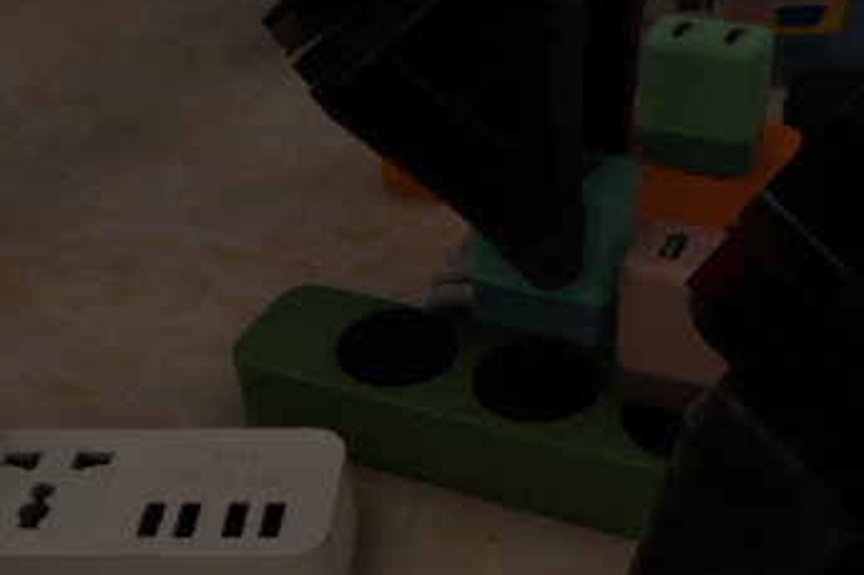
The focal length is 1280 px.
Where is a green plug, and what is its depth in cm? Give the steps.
Position in the image: (722, 69)
Opposite edges: (693, 170), (710, 20)
Apparent span = √((710 - 693)² + (170 - 20)²) = 151 px
Real span ≈ 5.0 cm
Depth = focal length × real span / apparent span = 1280 × 5.0 / 151 = 42.4 cm
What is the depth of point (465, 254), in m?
0.395
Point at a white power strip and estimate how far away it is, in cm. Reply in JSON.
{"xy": [239, 510], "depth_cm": 33.2}
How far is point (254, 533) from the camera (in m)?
0.320
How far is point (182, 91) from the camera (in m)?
0.596
